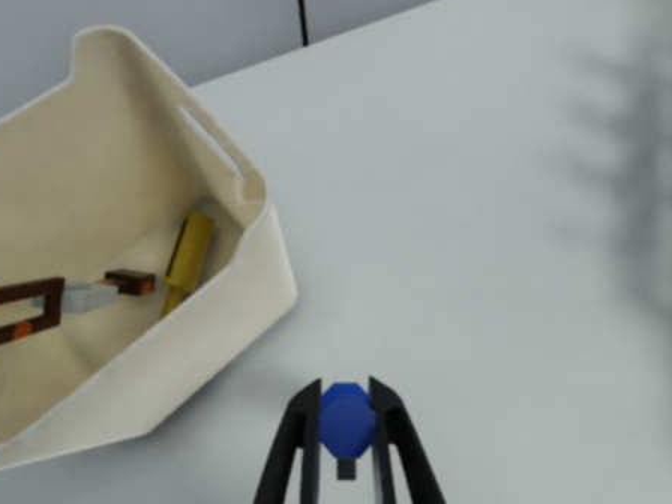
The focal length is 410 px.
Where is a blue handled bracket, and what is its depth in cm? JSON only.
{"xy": [335, 429], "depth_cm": 8.6}
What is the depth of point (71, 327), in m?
0.223
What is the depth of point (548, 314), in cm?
22.5
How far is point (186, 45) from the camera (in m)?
0.265
